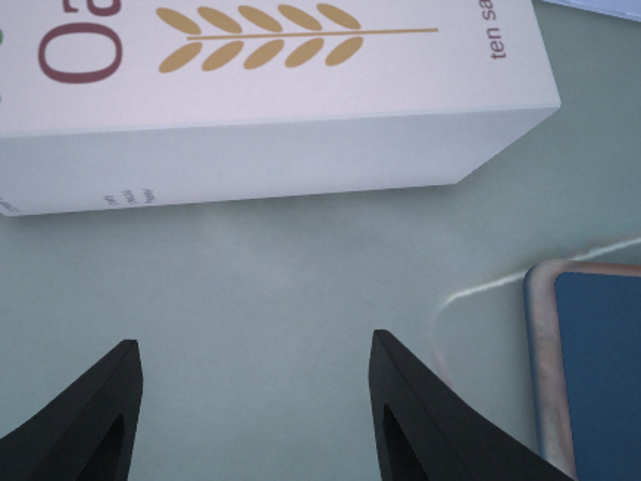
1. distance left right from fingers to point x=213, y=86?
left by 0.4 inches
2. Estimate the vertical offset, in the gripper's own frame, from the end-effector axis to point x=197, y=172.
up by 0.6 inches
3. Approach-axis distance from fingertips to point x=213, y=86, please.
~1.8 inches
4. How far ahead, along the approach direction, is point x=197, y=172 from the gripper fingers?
~2.4 inches
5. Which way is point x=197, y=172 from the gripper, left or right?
left
